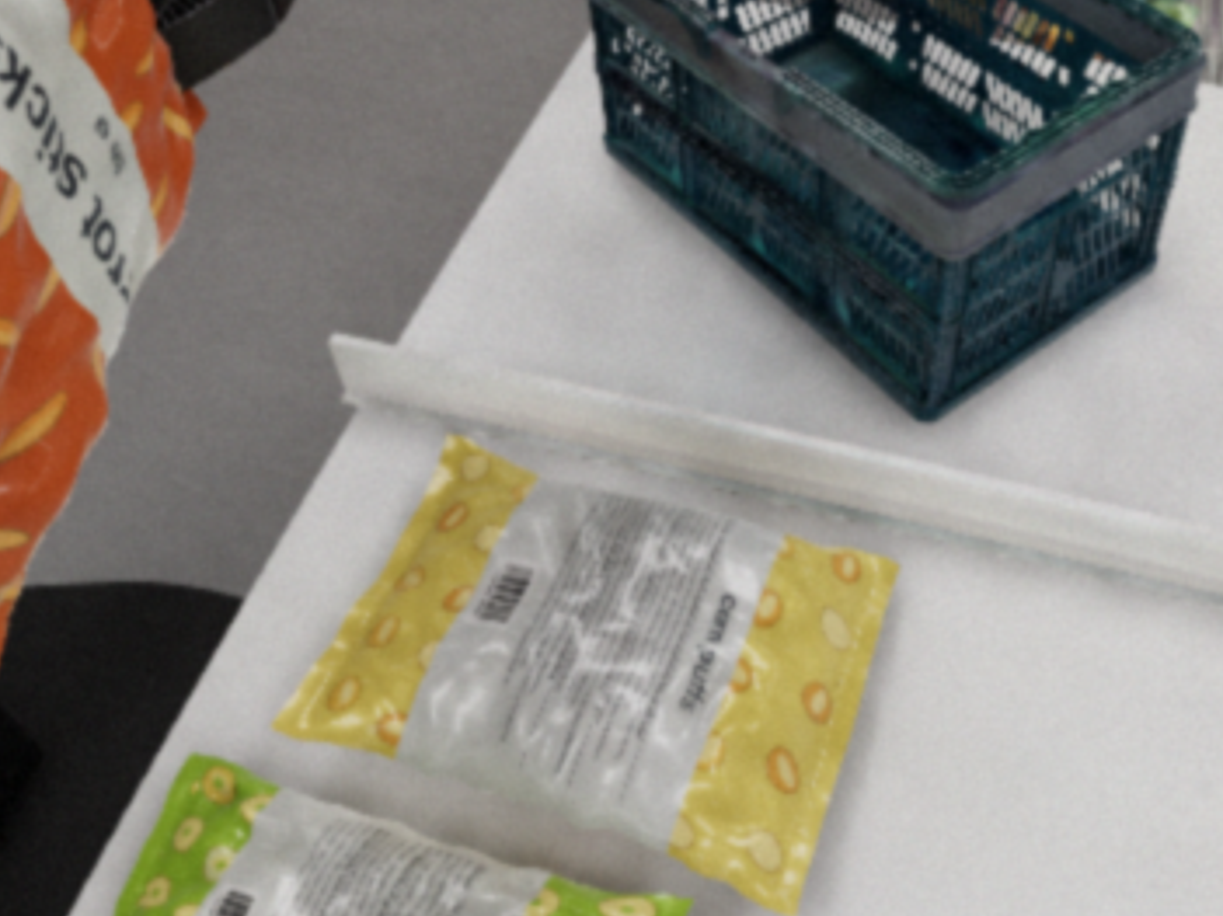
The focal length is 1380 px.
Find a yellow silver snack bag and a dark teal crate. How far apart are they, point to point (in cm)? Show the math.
Yellow silver snack bag: pixel (608, 607), depth ≈ 58.9 cm
Dark teal crate: pixel (841, 144), depth ≈ 63.5 cm
Gap in the image plane ≈ 24.2 cm
Depth gap = 63.5 − 58.9 = 4.6 cm
Distance = √(gap in the image plane² + depth gap²) = √(24.2² + 4.6²) = 24.6 cm
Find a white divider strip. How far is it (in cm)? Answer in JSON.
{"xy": [1099, 552], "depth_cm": 63.1}
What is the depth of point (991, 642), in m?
0.627
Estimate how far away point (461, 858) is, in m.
0.545
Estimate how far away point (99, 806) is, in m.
1.140
